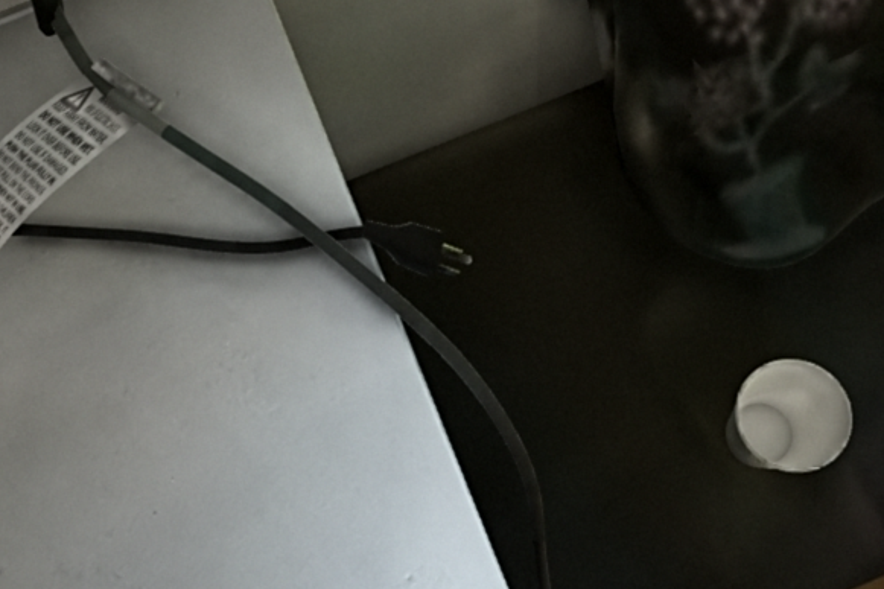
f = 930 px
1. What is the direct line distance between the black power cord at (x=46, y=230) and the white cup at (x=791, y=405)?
~605 millimetres.
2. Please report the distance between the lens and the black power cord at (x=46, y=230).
~494 millimetres.
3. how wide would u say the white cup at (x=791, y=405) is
~90 millimetres.
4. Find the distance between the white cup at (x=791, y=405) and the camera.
~807 millimetres.
